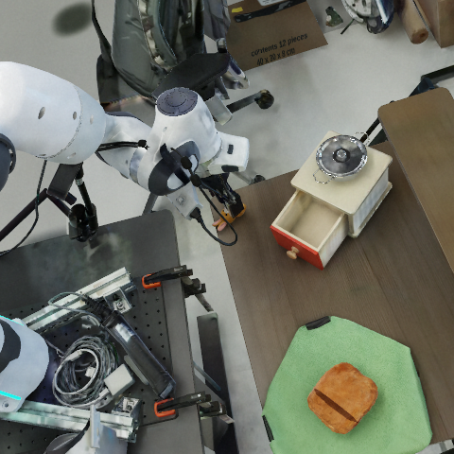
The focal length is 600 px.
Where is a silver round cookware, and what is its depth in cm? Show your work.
Location: (336, 162)
Endpoints: (317, 156), (366, 156)
Size in pixels = 366 - 317 = 49 px
Real size: about 9.6 cm
Depth = focal length * real size / size in pixels = 600 * 9.6 / 49 = 117.6 cm
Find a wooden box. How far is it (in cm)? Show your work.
Location: (317, 221)
Endpoints: (295, 175), (365, 224)
Size in pixels = sqrt((365 - 295)^2 + (224 - 175)^2) = 85 px
Real size: about 18.4 cm
Depth = focal length * real size / size in pixels = 600 * 18.4 / 85 = 129.9 cm
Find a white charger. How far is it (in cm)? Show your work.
Location: (114, 385)
Endpoints: (109, 389), (130, 371)
Size in pixels = sqrt((130 - 109)^2 + (389 - 371)^2) = 28 px
Real size: about 5.2 cm
Depth = focal length * real size / size in pixels = 600 * 5.2 / 28 = 111.4 cm
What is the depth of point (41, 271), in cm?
135.7
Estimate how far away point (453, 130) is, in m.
1.17
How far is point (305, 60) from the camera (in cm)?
246.3
